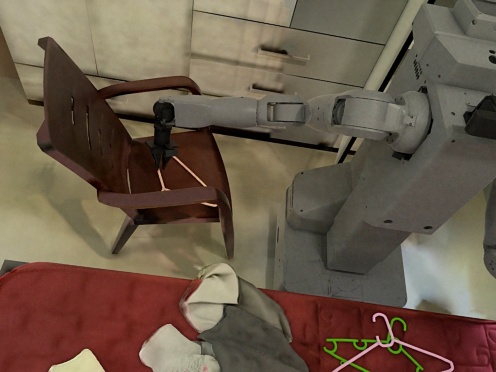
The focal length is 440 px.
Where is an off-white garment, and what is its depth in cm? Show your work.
Location: (198, 309)
Endpoints: (183, 295), (280, 305)
Size in pixels = sqrt((280 - 183)**2 + (305 - 295)**2) = 98 px
True size ~ 29.9 cm
Depth = focal length * true size / size in pixels = 440 * 29.9 / 98 = 134.2 cm
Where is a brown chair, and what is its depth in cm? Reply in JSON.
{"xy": [136, 208], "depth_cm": 135.4}
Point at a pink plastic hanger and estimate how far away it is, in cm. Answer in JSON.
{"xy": [341, 367], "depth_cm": 129.1}
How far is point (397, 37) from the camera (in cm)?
155.4
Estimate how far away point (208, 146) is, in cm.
182.9
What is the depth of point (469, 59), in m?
0.965
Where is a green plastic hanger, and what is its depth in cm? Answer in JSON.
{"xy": [329, 351], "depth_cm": 131.7}
